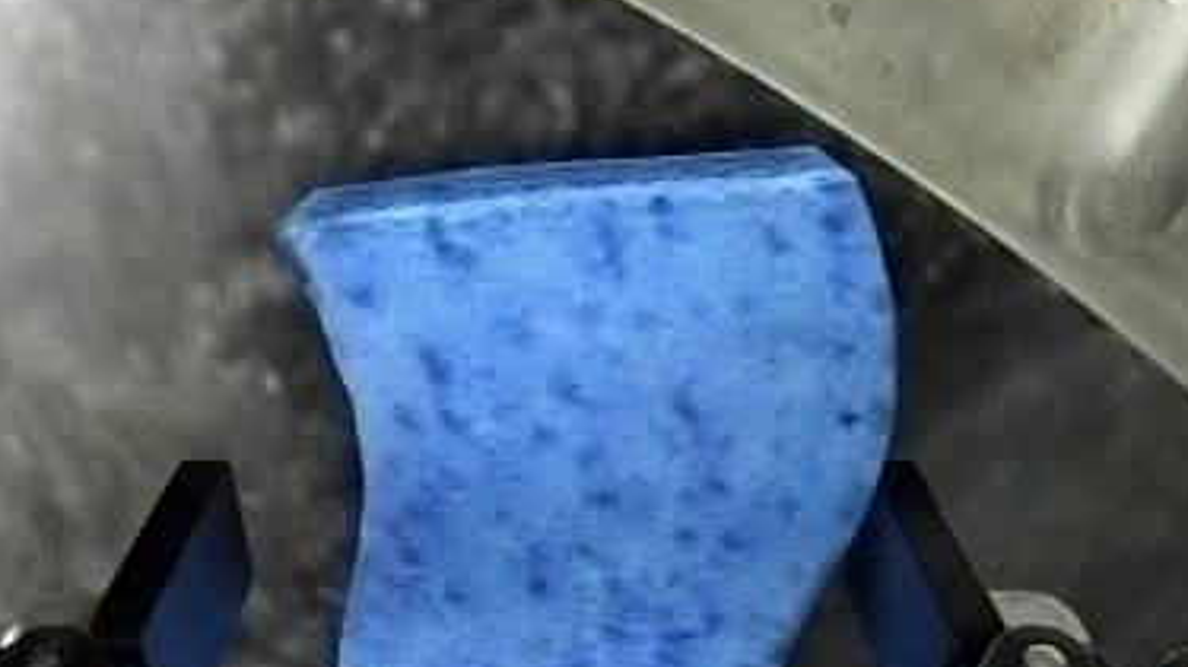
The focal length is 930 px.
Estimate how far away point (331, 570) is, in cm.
15.7
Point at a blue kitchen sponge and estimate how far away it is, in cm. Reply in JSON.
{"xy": [579, 649], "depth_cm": 12.9}
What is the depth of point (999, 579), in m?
0.157
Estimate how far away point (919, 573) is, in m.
0.100
